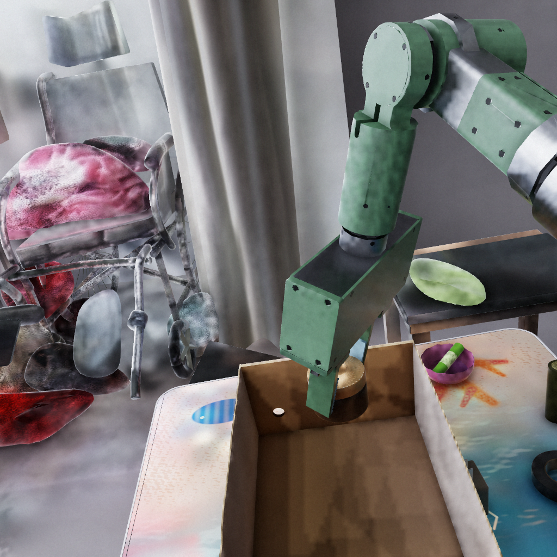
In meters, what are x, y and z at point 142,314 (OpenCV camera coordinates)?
(-0.324, 0.085, 1.248)

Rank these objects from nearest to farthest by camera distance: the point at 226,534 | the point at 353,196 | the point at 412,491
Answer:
the point at 353,196 → the point at 226,534 → the point at 412,491

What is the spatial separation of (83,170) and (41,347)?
50.7cm

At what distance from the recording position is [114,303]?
4.237ft

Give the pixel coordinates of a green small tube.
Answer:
(459, 350)

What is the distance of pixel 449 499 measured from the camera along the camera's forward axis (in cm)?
51.9

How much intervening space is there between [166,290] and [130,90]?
0.761 meters

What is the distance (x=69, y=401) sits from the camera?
134.8 cm

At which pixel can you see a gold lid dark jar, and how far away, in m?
[344,407], 0.474 m

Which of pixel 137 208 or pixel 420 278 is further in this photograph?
pixel 137 208

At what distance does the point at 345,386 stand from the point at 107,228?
45.98 inches

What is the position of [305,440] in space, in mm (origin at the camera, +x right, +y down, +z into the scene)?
(34, 203, 654)

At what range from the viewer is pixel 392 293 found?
1.516ft

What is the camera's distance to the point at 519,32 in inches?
13.39

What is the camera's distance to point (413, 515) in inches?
21.03

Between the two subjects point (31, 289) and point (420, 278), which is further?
point (31, 289)

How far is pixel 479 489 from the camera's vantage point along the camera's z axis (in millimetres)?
505

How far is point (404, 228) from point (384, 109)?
0.408 feet

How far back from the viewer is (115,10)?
5.705 ft
